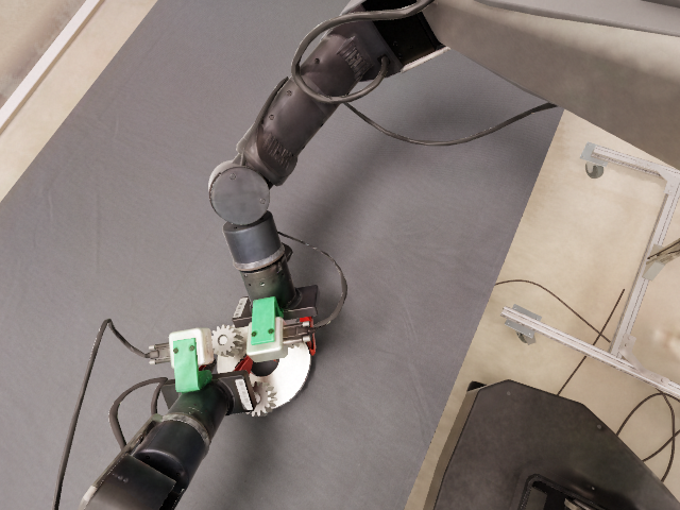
(1) Find the distance between the metallic planetary gear seen at (260, 389) and pixel (396, 197).
(A) 53 cm
(B) 35 cm
Solution: B
(2) What is the depth value of the metallic planetary gear seen at (260, 389)?
(A) 367 cm
(B) 188 cm
(C) 50 cm
(D) 97 cm
Solution: C
(3) Calculate the distance from pixel (159, 77) to pixel (435, 244).
(A) 100 cm
(B) 44 cm
(C) 66 cm
Solution: C
(4) From the camera, how far is pixel (187, 499)?
(A) 12 cm
(B) 51 cm
(C) 25 cm
(D) 104 cm
Solution: B
(5) distance from camera to pixel (530, 298)?
(A) 139 cm
(B) 97 cm
(C) 47 cm
(D) 67 cm
Solution: A
(6) For this image, determine the depth of pixel (435, 244).
(A) 57 cm
(B) 28 cm
Solution: A
(7) How far back from the lens is pixel (379, 205)?
(A) 28 cm
(B) 61 cm
Solution: B
(8) If you stretched a string from pixel (187, 499) straight to pixel (359, 355), how long would it be?
(A) 15 cm
(B) 7 cm
(C) 30 cm
(D) 4 cm
Solution: C
